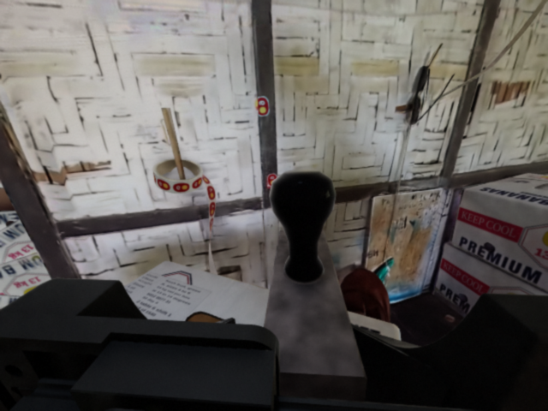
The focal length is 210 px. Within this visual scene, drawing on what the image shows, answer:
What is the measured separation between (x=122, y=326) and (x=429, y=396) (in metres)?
0.08

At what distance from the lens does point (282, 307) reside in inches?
4.11

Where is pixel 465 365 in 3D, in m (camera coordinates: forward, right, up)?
(0.051, 0.045, -0.038)

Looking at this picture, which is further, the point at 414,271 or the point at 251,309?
the point at 414,271

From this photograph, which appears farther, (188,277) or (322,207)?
(188,277)

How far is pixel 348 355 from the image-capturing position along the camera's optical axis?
0.08 meters

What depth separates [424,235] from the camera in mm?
803

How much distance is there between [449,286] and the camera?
85.6 centimetres

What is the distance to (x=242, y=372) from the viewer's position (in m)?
0.03

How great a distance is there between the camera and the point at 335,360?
0.08 meters

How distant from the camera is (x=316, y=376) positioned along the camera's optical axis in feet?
0.25

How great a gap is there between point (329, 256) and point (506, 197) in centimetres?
84.4

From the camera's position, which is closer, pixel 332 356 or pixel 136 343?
pixel 136 343

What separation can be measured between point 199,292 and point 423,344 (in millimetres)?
834

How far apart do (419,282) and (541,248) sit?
0.40 meters

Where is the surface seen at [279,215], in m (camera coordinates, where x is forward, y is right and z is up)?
(0.108, 0.003, -0.005)

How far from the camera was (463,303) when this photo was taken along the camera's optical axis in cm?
79.9
